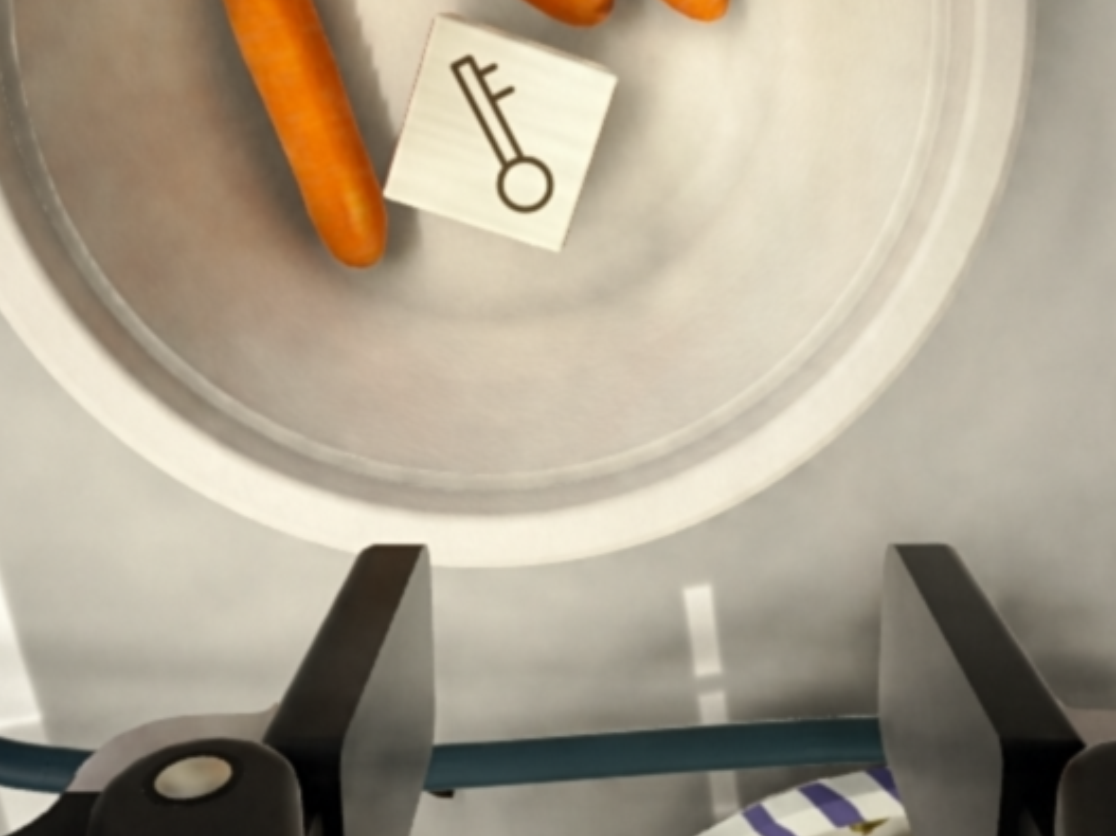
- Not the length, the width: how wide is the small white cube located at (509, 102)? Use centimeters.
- about 3.0 centimeters
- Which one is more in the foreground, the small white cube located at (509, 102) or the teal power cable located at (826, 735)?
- the small white cube
